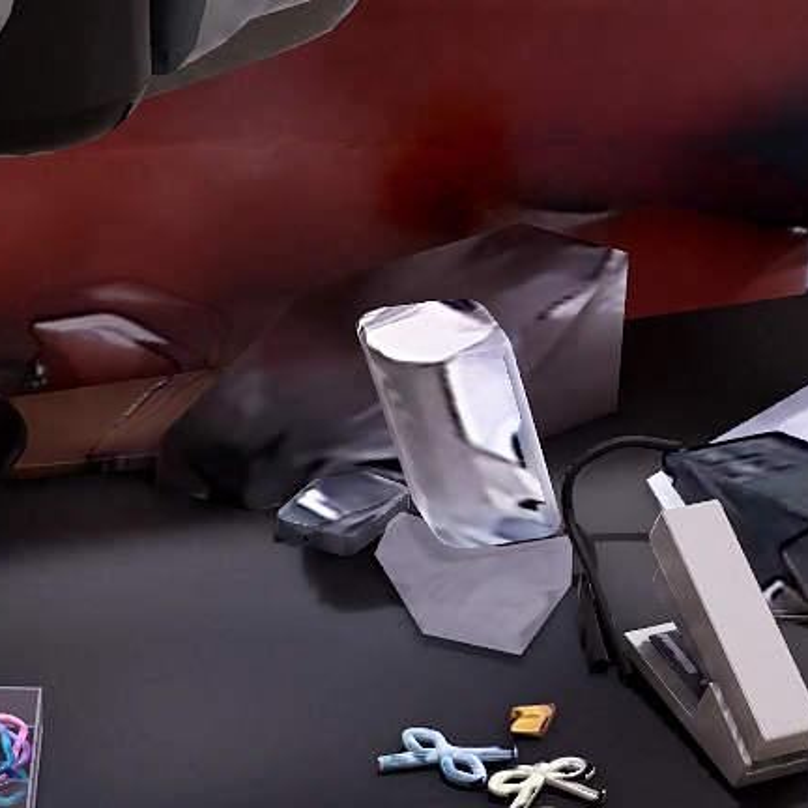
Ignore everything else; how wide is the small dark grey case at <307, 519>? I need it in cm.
Somewhere near 6 cm.
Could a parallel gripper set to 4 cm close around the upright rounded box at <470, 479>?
nope
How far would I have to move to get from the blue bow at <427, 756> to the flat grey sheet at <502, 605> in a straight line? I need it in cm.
Approximately 13 cm.
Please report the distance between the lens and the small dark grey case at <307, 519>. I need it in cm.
It's 188 cm away.
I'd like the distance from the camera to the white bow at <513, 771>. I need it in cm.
The white bow at <513, 771> sits about 171 cm away.
